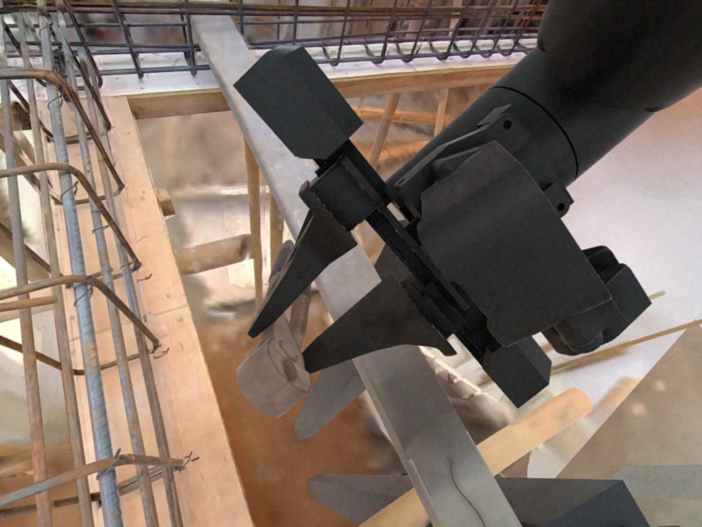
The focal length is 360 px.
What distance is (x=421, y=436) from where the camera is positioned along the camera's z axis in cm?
45.1

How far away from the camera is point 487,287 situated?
0.096 m

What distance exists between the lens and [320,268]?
0.155m

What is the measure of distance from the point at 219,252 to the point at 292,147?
889 mm

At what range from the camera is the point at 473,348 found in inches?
8.55

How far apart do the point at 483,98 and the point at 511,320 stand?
0.334ft

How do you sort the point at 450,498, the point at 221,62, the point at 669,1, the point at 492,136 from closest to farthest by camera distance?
the point at 669,1
the point at 492,136
the point at 450,498
the point at 221,62

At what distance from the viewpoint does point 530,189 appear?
84 mm

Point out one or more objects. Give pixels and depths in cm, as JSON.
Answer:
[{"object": "grey beam", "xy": [419, 407], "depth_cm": 46.9}, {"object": "dark rebar cage", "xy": [284, 9], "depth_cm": 82.1}, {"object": "pale wooden pole", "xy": [522, 434], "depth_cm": 87.2}, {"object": "wooden beam", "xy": [443, 84], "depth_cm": 117.6}]

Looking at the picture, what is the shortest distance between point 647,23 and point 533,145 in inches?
2.10

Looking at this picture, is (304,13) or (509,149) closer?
(509,149)

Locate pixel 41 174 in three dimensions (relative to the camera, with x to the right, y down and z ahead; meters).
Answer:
(-0.487, -0.140, 0.561)

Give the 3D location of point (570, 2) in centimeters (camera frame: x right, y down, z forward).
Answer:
(6.2, -7.3, 10.0)

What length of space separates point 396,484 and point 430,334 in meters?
1.169

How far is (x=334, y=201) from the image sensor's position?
141 millimetres

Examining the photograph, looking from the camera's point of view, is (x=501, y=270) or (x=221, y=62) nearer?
(x=501, y=270)

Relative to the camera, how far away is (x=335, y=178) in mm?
139

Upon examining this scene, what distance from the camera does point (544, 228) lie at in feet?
0.283
